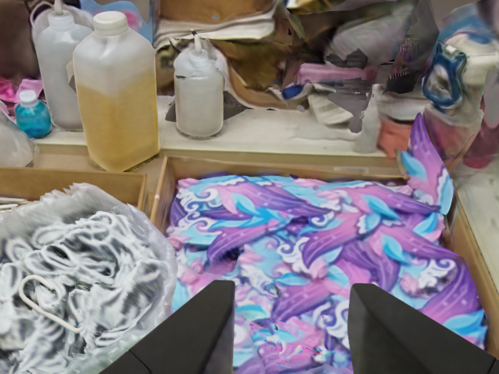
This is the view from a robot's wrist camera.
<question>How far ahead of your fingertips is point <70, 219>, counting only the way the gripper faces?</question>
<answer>That'd be 0.346 m.</answer>
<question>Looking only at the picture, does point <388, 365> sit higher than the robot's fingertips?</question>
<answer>Nope.</answer>
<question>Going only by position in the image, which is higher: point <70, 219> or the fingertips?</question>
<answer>In the image, point <70, 219> appears higher than the fingertips.</answer>
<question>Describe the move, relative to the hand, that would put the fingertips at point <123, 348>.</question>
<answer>Looks like 0.095 m to the left, 0.173 m down and 0.246 m forward.</answer>
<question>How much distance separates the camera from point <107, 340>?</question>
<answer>Roughly 0.408 m.</answer>
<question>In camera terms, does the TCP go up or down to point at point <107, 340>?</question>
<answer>Shift down, then it points at point <107, 340>.</answer>
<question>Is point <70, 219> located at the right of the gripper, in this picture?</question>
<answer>nope</answer>
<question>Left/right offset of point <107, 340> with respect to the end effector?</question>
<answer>0.109 m to the left, roughly.</answer>
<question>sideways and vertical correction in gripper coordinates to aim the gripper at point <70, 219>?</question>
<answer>The sideways and vertical offset from the gripper's axis to point <70, 219> is 0.156 m to the left and 0.118 m down.</answer>
